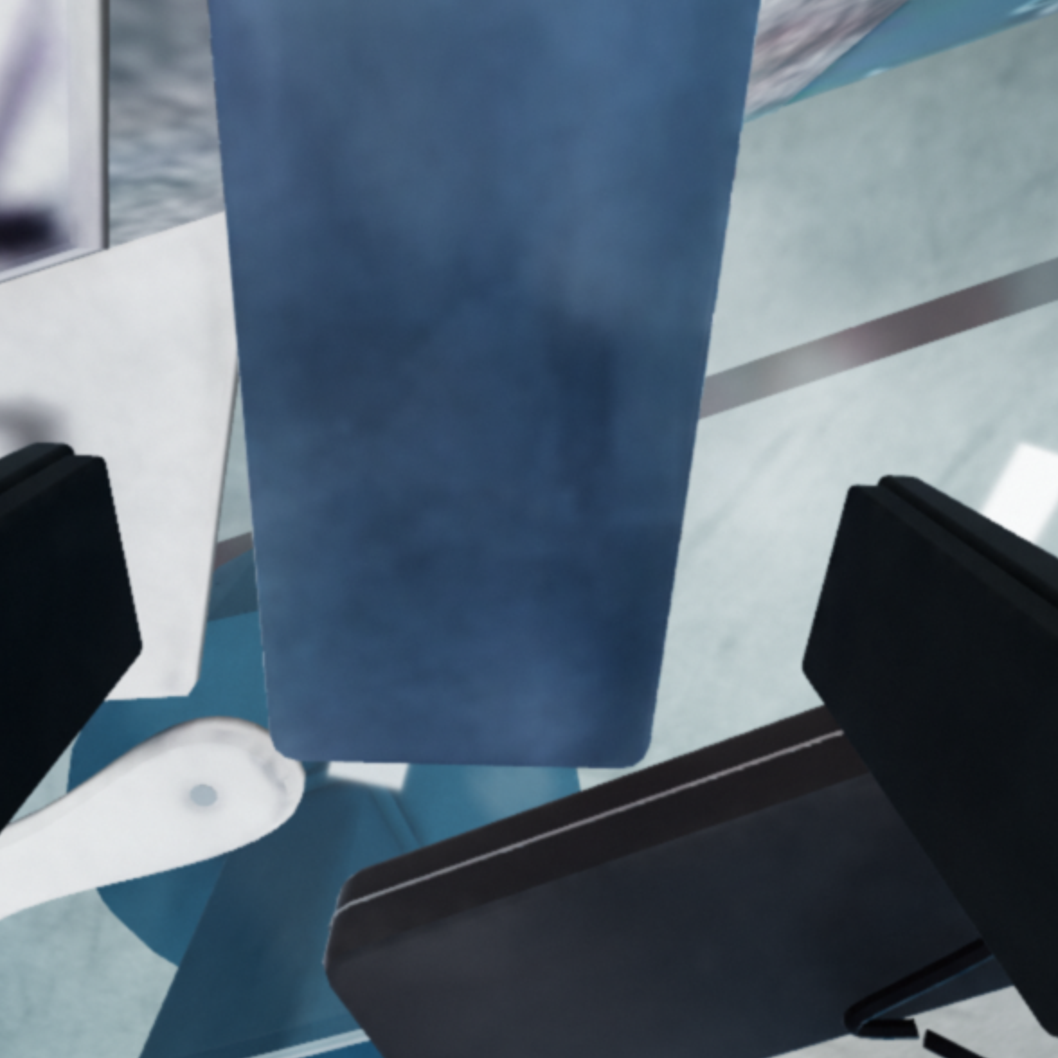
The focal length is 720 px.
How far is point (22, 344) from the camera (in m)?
0.106
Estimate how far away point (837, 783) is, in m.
0.124
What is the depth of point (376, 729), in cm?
11.8
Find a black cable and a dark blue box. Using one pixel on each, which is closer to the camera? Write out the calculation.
Black cable: pixel (891, 997), depth ≈ 12.7 cm
Dark blue box: pixel (445, 452), depth ≈ 10.1 cm
Compare the depths: 10.1 < 12.7
Answer: dark blue box
